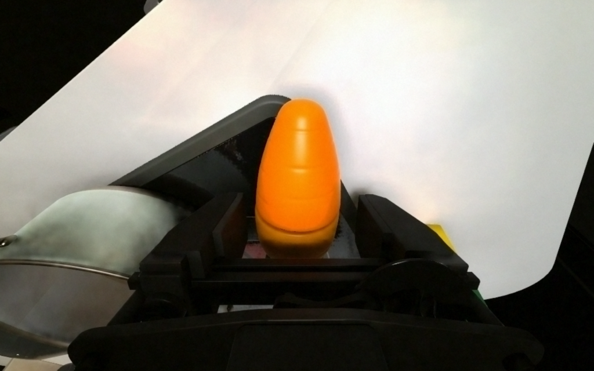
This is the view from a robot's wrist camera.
Input: What width must the gripper clear to close on the toy carrot located at column 298, row 192? Use a full sentence.
Output: The breadth of the toy carrot located at column 298, row 192 is about 3 cm.
Input: Give me the depth of the toy carrot located at column 298, row 192. Use a full sentence.
Output: The range from the camera to the toy carrot located at column 298, row 192 is 8 cm.
Input: Next: overall length of the toy carrot located at column 298, row 192. Use a full sentence.
Output: Based on the photo, the length of the toy carrot located at column 298, row 192 is estimated at 5 cm.
